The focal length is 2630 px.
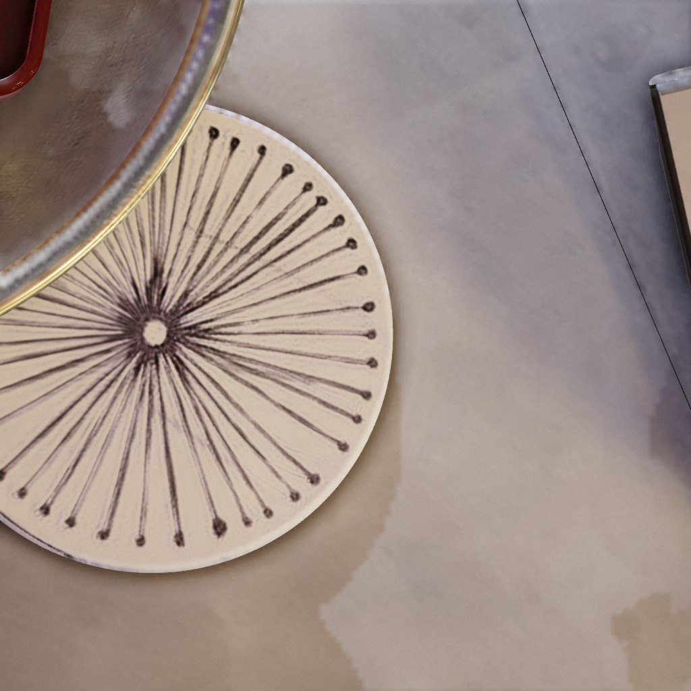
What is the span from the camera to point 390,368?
57.2 centimetres

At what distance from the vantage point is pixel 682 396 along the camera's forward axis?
1.911 feet

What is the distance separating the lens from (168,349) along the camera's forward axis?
0.57 meters

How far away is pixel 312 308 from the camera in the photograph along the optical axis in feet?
1.88

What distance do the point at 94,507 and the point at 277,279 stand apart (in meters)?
0.06

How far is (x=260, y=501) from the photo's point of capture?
0.56 metres

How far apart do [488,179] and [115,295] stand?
88 millimetres

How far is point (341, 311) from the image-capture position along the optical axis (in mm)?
572

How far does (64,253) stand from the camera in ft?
1.64

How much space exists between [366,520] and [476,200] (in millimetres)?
76

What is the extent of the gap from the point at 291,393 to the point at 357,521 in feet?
0.10

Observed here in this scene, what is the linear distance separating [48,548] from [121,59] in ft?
0.35

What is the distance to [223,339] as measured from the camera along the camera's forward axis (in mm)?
570

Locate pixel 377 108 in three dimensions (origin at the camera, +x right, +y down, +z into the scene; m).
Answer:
(0.007, -0.053, 0.590)

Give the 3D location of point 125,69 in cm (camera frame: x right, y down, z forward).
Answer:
(-4.7, -5.9, 55.7)

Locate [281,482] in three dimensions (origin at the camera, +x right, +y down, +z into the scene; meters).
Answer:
(-0.014, 0.029, 0.565)

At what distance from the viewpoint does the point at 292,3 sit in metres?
0.59
